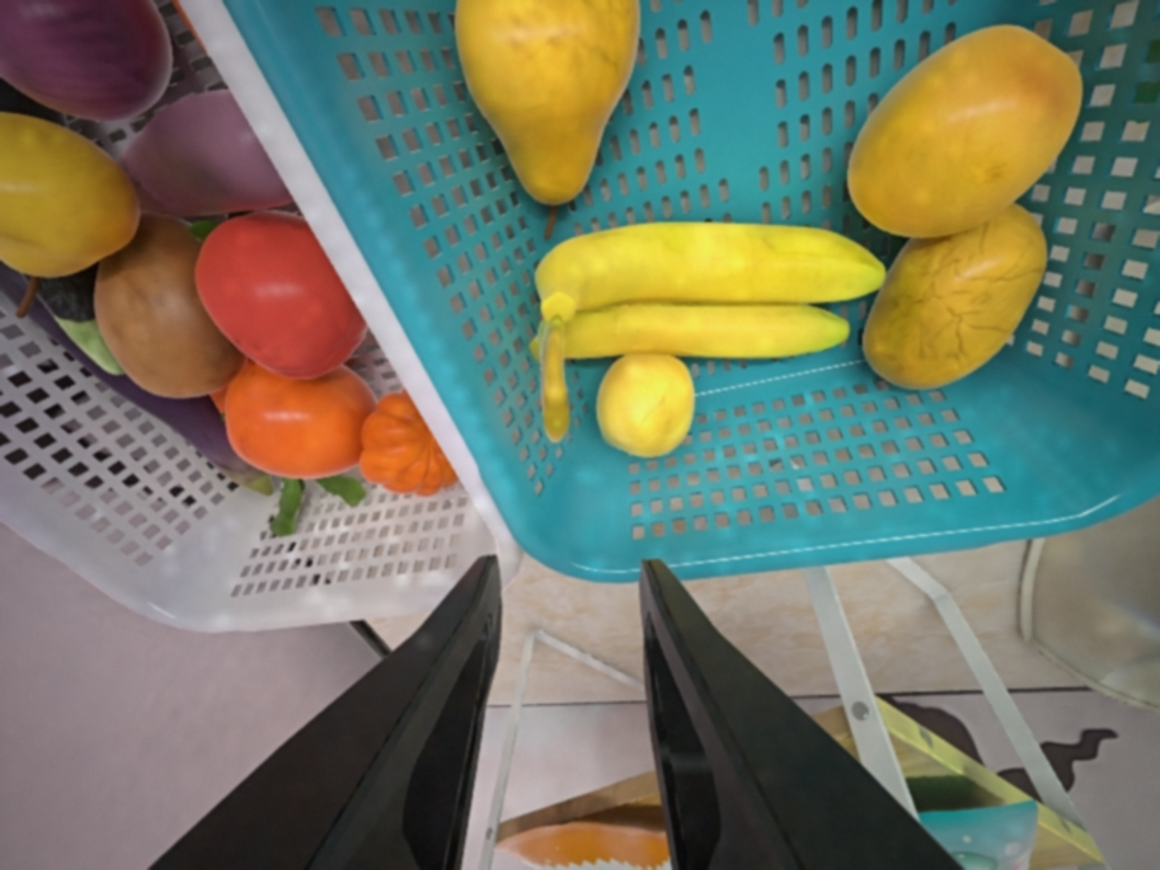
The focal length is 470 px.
Input: Measure the width of the yellow lemon at pixel (645, 416) from the image. Use centimeters. Answer in JSON.
Output: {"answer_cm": 5.0}
Input: Farther one, the yellow fruit at pixel (56, 231) or the orange yellow fruit at pixel (932, 121)? Answer in JSON.
Output: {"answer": "yellow fruit"}
Input: i need the depth for the yellow bananas at pixel (755, 302)
Use centimeters. Answer in JSON.
Output: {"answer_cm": 23.2}
Input: How far would I have to move to get from the yellow fruit at pixel (56, 231) to the orange yellow fruit at pixel (932, 121) in a straight line in centimeters? Answer in JSON.
Output: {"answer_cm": 31.5}
